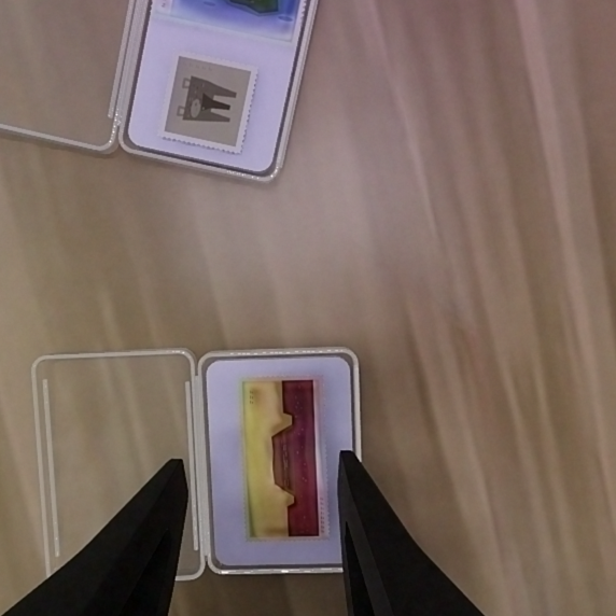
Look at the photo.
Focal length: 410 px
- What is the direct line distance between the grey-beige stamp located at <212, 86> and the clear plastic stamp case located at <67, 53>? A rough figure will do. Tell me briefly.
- Close to 5 cm.
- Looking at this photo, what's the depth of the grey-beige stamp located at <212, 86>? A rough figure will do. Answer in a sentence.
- That's 14 cm.
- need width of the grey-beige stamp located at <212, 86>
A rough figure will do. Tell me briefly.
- Probably around 3 cm.
